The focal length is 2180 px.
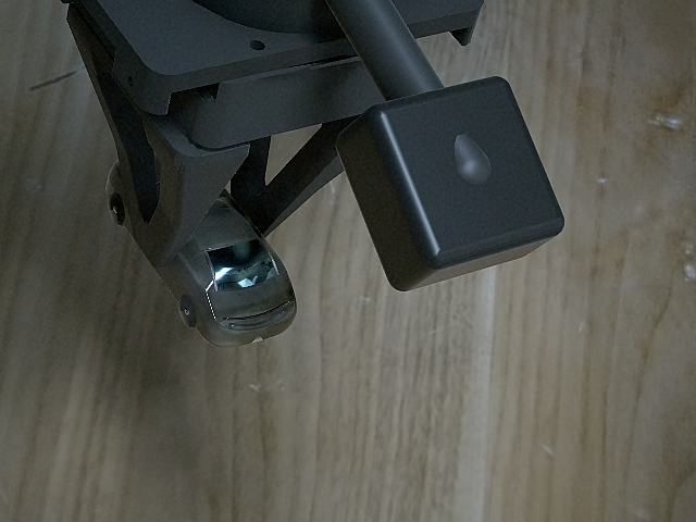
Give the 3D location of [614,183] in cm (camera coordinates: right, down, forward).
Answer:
(10.2, -3.0, 83.5)

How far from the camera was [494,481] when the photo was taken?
71.0cm

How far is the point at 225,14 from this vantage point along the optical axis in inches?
21.46

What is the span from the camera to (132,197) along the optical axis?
2.021 ft

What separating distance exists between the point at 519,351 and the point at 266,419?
10.2cm

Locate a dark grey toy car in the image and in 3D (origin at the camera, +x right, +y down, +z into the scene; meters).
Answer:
[234, 277], at (-0.032, 0.005, 0.613)

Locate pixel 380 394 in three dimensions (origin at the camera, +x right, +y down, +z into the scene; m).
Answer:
(0.011, 0.044, 0.725)

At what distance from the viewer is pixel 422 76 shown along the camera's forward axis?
519mm

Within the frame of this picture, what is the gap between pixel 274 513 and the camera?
0.68 m

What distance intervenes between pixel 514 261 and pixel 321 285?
0.08 meters

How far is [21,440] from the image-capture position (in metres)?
0.67

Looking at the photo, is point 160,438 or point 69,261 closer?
point 160,438

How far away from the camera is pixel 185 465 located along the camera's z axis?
682 mm

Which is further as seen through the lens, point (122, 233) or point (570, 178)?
point (570, 178)

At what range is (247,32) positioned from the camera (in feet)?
1.78

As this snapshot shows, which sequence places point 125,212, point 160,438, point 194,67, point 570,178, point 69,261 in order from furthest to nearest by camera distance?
point 570,178 → point 69,261 → point 160,438 → point 125,212 → point 194,67

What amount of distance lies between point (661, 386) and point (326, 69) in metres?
0.25

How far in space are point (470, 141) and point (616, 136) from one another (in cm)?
35.3
